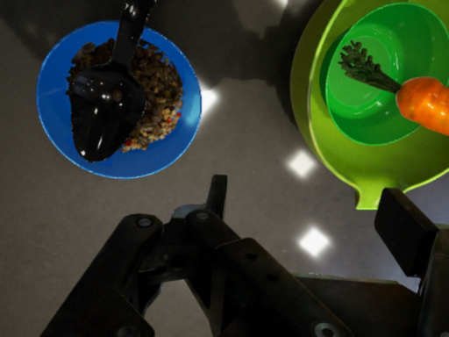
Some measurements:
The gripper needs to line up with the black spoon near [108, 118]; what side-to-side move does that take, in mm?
Left by 137 mm.
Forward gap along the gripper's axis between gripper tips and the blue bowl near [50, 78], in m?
0.100 m.
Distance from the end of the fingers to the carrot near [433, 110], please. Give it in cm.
18.8 cm.
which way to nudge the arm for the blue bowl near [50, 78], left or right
Left.
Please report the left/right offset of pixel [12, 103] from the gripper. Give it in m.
Left by 0.217 m.
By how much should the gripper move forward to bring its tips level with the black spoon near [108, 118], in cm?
11.4 cm.
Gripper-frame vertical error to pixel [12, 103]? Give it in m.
Up by 0.018 m.
